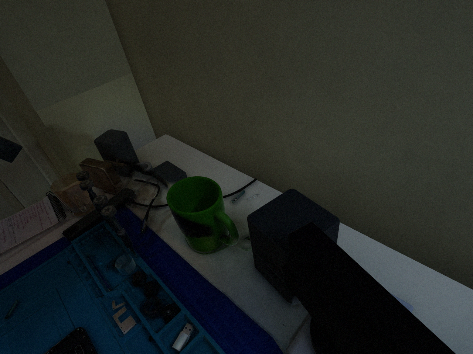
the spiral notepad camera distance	582 millimeters
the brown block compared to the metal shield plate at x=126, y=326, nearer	the metal shield plate
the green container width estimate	81 millimeters
